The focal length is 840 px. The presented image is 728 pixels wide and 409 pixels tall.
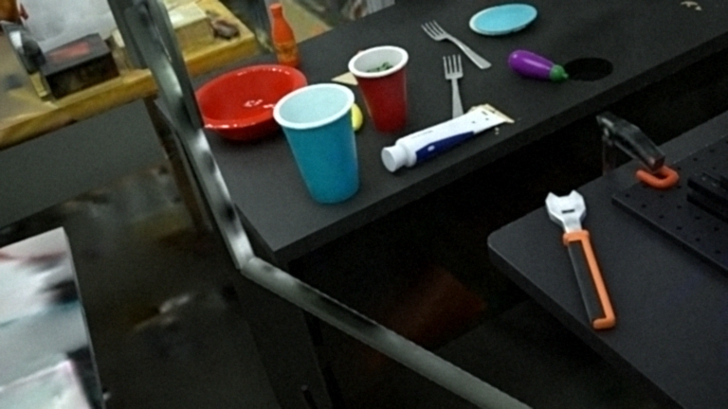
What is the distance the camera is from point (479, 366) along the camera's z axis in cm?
176.0

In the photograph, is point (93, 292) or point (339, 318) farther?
point (93, 292)

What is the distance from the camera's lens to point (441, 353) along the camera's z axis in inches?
71.23

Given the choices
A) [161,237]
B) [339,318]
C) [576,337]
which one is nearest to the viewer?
[339,318]

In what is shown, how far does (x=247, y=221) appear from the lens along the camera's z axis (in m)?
1.052

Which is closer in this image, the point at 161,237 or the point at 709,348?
the point at 709,348

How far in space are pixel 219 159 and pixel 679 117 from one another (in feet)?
2.234

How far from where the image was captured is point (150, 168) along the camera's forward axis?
266.7 cm

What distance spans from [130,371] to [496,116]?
1205mm

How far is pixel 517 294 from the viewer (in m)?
1.257

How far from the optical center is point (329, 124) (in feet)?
3.154

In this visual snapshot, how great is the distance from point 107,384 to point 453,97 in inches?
46.38

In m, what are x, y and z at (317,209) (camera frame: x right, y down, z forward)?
(-0.058, 0.006, 1.035)

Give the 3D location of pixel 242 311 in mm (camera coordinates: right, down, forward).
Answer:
(-296, 262, 2037)

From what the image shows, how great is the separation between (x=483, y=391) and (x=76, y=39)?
108.6 cm

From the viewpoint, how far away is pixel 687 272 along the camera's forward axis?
824 mm

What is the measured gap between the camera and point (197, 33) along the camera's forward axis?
142.0cm
